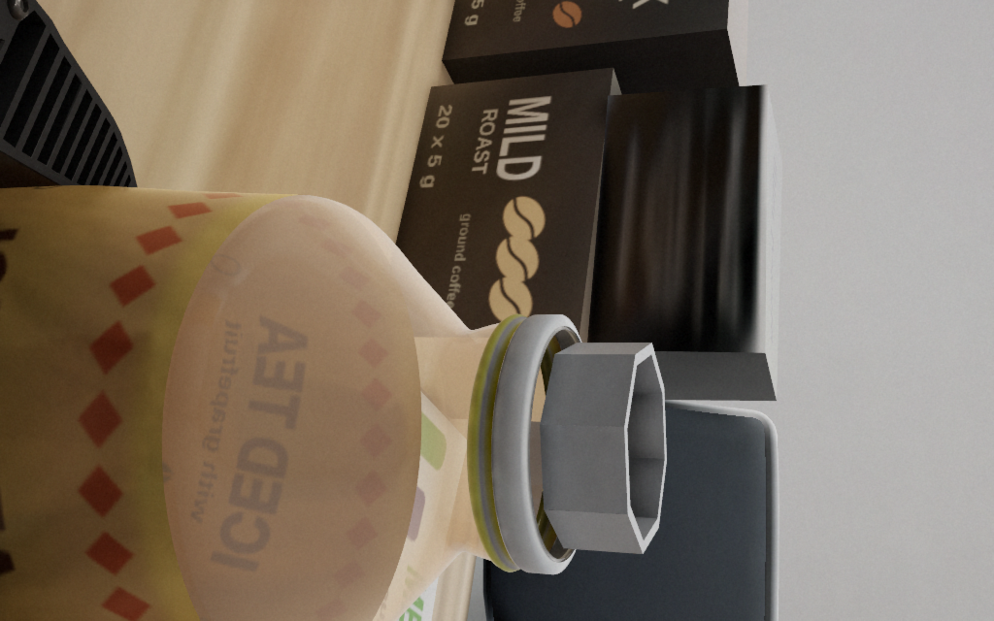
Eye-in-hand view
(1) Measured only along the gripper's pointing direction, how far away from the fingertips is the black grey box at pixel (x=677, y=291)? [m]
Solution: 0.263
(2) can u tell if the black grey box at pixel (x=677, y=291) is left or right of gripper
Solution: right
